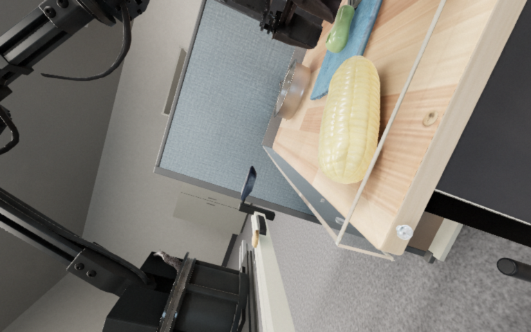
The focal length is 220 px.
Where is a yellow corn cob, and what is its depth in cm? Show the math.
Pixel: (340, 115)
Opposite edges: (322, 116), (379, 122)
Size in the image = sqrt((379 - 322)^2 + (122 - 116)^2) = 57 px
Physical size: about 3.1 cm
Distance = focal length * physical size / size in the image = 220 * 3.1 / 57 = 12.0 cm
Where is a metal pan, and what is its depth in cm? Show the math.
Pixel: (296, 81)
Opposite edges: (282, 118), (300, 64)
Size in the image = sqrt((300 - 282)^2 + (118 - 64)^2) = 57 px
Physical size: about 8.7 cm
Distance = focal length * physical size / size in the image = 220 * 8.7 / 57 = 33.6 cm
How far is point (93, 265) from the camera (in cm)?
23.6
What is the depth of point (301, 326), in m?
1.140
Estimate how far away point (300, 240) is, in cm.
149.4
